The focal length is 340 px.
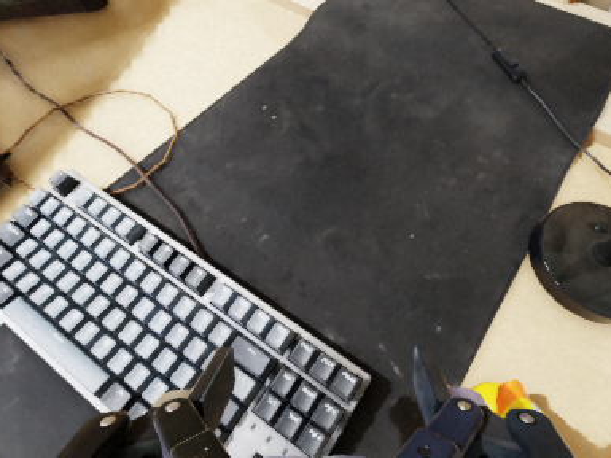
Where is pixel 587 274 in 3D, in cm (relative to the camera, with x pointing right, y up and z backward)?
(25.4, -4.1, -27.8)

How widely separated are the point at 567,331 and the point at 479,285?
0.273 feet

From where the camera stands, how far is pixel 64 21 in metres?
0.557

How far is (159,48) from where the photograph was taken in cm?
51.1

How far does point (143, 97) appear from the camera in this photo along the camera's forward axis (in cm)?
46.3

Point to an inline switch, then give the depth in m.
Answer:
(521,73), 0.388 m

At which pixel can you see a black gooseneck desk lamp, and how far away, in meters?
[599,282], 0.274 meters

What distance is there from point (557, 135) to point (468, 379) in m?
0.301

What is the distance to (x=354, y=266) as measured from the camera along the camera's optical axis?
1.062 feet

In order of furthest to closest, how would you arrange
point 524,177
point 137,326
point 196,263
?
1. point 524,177
2. point 196,263
3. point 137,326

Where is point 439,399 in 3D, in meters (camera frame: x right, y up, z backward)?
(0.049, -0.063, -0.119)

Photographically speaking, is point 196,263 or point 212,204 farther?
point 212,204

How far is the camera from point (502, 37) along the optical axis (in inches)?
17.39

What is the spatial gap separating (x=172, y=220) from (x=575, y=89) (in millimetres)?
496

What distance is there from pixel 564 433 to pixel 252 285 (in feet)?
0.937

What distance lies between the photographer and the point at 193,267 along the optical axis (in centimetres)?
30.2

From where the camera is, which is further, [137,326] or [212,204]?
[212,204]

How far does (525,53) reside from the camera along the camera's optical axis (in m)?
0.422

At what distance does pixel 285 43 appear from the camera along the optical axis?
49.8 centimetres
